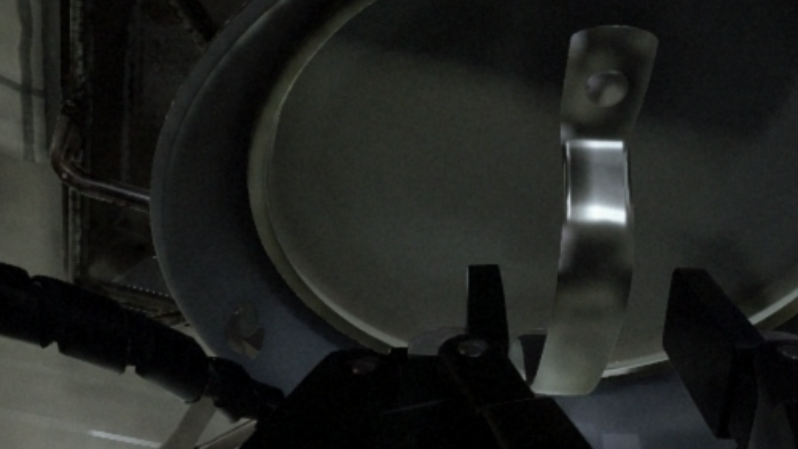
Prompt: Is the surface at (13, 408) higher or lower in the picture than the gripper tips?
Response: lower

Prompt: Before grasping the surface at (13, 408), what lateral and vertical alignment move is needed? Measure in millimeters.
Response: 241 millimeters to the left and 125 millimeters down

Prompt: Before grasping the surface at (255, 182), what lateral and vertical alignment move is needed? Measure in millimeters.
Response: 80 millimeters to the left and 24 millimeters up

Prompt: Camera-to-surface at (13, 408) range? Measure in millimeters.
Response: 342 millimeters

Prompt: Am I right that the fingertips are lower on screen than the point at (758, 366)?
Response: no

